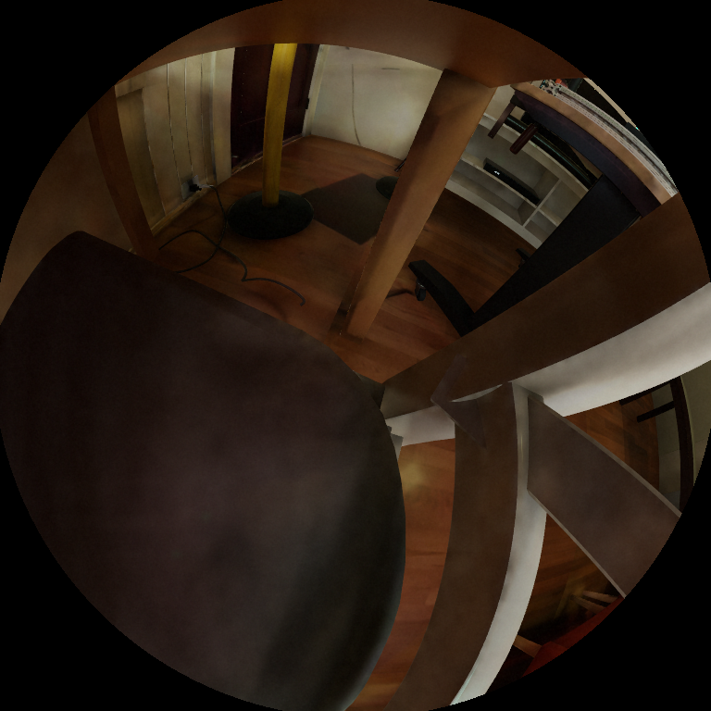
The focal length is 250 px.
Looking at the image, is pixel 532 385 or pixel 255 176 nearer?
pixel 532 385

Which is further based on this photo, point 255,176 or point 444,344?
point 255,176

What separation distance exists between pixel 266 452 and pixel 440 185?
35.7 centimetres

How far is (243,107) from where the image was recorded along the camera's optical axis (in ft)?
2.276

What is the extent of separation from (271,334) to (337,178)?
1.341 m

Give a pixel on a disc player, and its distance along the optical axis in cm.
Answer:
(532, 193), 91.0 cm

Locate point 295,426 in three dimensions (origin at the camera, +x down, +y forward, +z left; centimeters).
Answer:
(2.9, 9.7, 2.4)

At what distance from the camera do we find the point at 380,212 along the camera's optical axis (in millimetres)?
1005

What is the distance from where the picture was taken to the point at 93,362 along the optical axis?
3.04 inches

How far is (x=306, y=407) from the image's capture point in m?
0.102

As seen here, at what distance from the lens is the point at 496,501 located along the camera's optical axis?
2.39 inches

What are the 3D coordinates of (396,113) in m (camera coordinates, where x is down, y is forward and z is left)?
(-1.668, 1.129, -0.284)

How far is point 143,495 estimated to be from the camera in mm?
64

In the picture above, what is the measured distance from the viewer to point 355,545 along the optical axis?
0.267ft

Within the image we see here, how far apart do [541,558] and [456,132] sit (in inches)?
46.15

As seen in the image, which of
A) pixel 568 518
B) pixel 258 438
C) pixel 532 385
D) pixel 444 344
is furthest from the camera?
pixel 444 344

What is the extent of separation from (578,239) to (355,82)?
1.812 m

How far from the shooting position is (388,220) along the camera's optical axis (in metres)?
0.348

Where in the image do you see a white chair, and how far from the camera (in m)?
(517,403), 0.065 m
